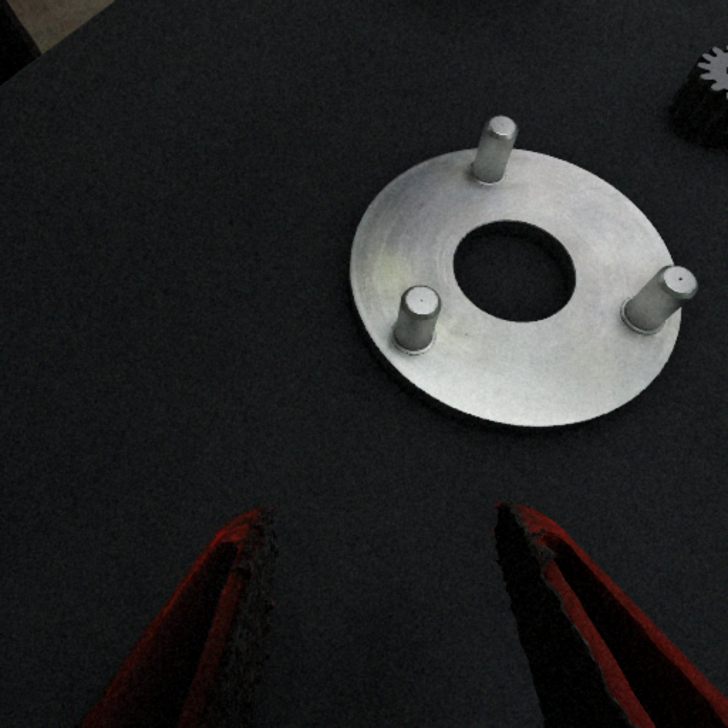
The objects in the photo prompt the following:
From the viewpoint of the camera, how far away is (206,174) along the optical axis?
241mm

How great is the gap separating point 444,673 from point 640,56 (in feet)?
1.060

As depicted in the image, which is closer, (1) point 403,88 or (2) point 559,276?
(2) point 559,276

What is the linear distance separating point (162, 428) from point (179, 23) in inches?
9.35

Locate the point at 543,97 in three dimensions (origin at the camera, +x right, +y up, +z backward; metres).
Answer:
(0.095, 0.140, -0.268)

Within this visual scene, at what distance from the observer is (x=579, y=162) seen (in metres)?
0.250

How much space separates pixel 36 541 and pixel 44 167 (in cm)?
17.2

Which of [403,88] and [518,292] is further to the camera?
[403,88]

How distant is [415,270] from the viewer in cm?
21.1

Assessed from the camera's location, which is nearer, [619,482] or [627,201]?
[619,482]

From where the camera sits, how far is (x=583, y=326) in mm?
202

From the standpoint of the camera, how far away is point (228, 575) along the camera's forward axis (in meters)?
0.075

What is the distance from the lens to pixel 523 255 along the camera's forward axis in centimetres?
22.6

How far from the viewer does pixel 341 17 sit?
0.956 ft

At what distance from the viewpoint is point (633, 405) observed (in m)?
0.198

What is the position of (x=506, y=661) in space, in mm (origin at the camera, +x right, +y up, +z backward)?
(45, -94, -161)

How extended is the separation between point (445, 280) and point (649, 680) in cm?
16.2
